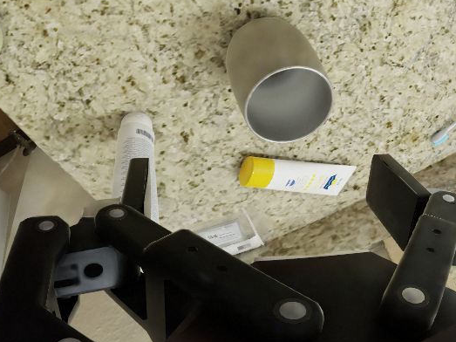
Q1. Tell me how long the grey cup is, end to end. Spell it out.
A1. Twelve centimetres

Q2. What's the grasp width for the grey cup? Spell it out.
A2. Eight centimetres

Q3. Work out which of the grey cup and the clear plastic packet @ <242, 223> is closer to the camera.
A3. The grey cup

